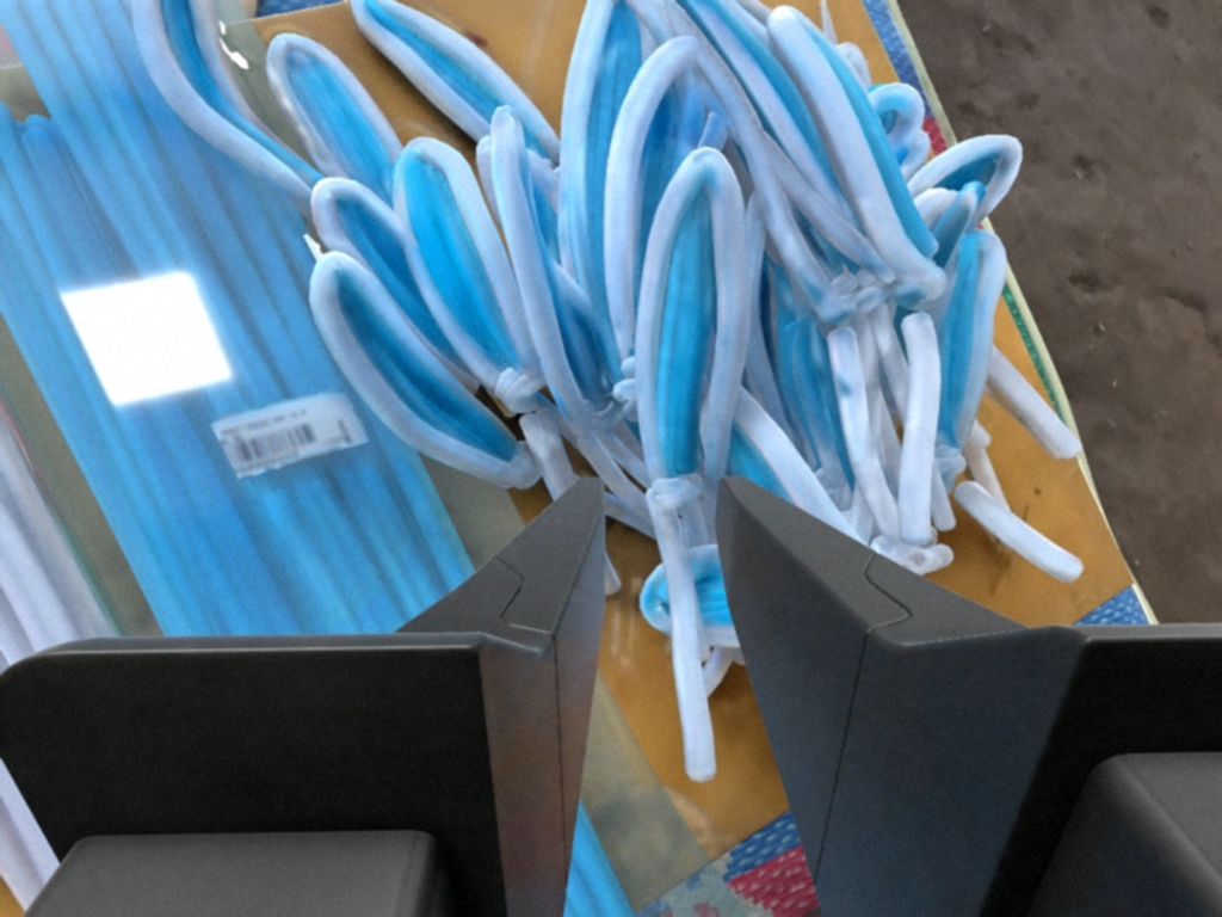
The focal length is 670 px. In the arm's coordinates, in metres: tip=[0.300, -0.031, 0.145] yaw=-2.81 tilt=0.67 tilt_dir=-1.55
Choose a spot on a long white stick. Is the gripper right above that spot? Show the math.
Long white stick: at (41, 594)
Spot straight below the gripper: (559, 542)
Gap right in the image ~ -0.128 m
Gap up in the image ~ -0.014 m
Image right, in the arm's axes = (cos(yaw), sin(yaw)) = (cos(-2.81), sin(-2.81)) = (-0.946, -0.326)
Image up, in the arm's axes = (-sin(yaw), cos(yaw)) = (0.326, -0.946)
Move = gap right * image right + gap up * image up = -0.128 * (-0.946, -0.326) + (-0.014) * (0.326, -0.946) = (0.117, 0.055) m
Goal = tip + move = (0.300, -0.031) + (0.117, 0.055) = (0.417, 0.024) m
Length of the move = sqrt(0.117**2 + 0.055**2) = 0.129 m
Lined up (within 0.02 m)? 0.129 >= 0.02, so no
